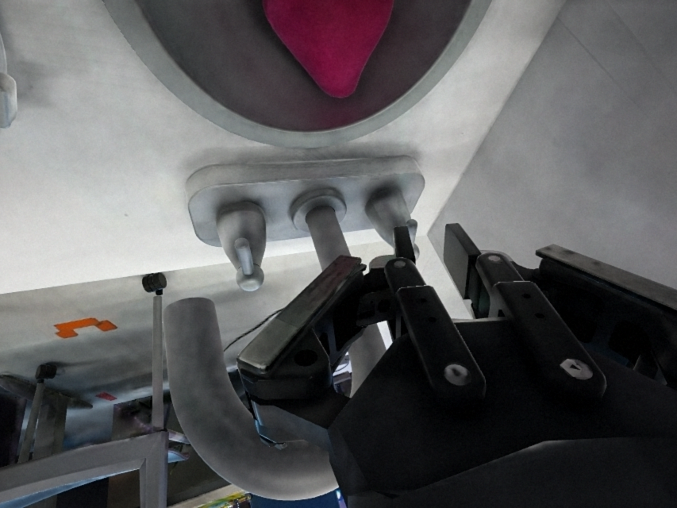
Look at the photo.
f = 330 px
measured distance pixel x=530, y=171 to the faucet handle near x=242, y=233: 18 centimeters.
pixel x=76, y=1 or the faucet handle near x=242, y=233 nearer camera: Pixel x=76, y=1.
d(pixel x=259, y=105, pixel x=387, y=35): 9 centimeters.
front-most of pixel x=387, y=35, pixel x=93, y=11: Pixel x=93, y=11.
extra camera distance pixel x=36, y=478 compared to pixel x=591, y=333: 57 centimeters.
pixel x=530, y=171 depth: 20 centimeters.
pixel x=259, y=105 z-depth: 18 centimeters.
